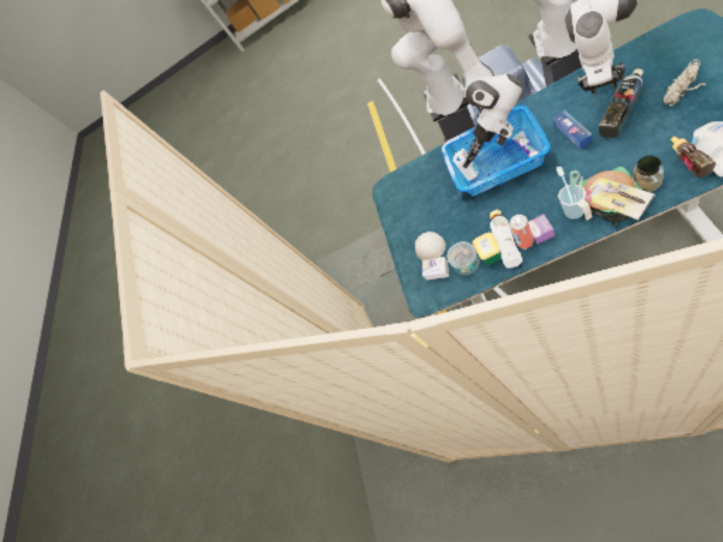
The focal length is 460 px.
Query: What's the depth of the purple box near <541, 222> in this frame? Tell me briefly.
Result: Somewhere near 1.57 m.
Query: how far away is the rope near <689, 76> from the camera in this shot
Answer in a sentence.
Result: That's 1.56 m.
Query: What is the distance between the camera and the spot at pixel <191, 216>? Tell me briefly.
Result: Roughly 1.39 m from the viewpoint.
